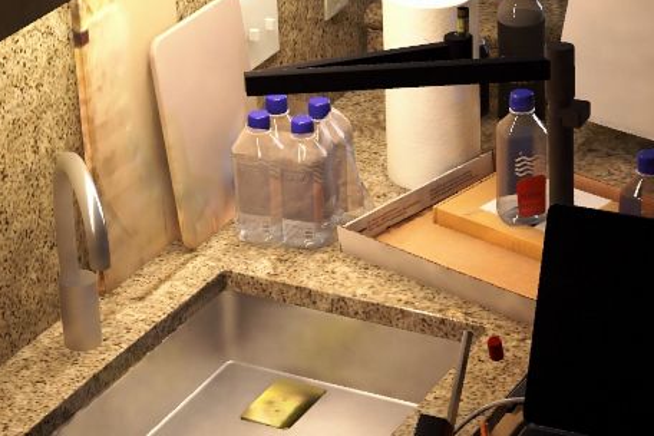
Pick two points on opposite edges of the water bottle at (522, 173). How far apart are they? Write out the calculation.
True size ~ 15.2 cm
Opposite edges: (522, 113), (522, 225)
Size in pixels = 225 - 113 = 112 px
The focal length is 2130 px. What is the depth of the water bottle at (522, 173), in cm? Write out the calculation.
Depth = focal length * true size / size in pixels = 2130 * 15.2 / 112 = 289.1 cm
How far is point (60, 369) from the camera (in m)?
2.596
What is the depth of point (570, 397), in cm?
201.1
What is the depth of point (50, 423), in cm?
251.2
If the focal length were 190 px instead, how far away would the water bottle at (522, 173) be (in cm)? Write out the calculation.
Depth = focal length * true size / size in pixels = 190 * 15.2 / 112 = 25.8 cm
